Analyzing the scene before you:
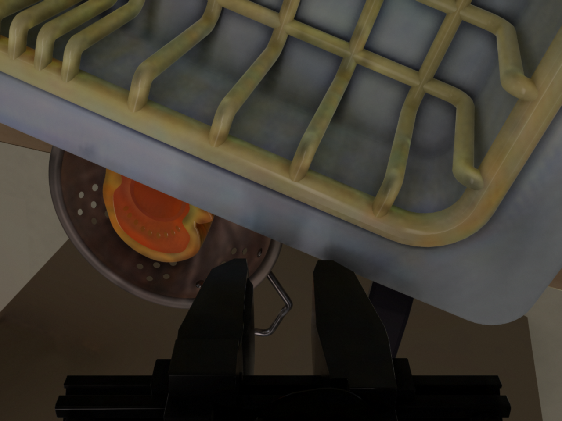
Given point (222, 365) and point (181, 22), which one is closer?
point (222, 365)

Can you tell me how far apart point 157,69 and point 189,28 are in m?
0.031

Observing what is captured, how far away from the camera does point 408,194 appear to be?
19.9cm

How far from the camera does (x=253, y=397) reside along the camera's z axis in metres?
0.141

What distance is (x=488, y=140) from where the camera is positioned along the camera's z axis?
17.7 cm

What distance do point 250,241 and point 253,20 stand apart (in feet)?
0.319

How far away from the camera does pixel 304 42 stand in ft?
0.704

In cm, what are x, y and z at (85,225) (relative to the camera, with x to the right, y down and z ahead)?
(-8.5, 0.7, 27.4)

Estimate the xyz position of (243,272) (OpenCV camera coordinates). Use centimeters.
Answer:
(-1.0, 1.7, 17.0)

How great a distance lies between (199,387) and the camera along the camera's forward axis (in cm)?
13.4

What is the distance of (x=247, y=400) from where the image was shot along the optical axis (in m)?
0.140

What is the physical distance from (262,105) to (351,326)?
0.095 metres

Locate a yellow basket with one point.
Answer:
(109,102)

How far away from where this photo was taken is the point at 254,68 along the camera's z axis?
19.3cm

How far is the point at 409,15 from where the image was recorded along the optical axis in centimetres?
20.2

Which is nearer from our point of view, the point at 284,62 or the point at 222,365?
the point at 222,365

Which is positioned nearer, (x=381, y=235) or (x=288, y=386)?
(x=288, y=386)
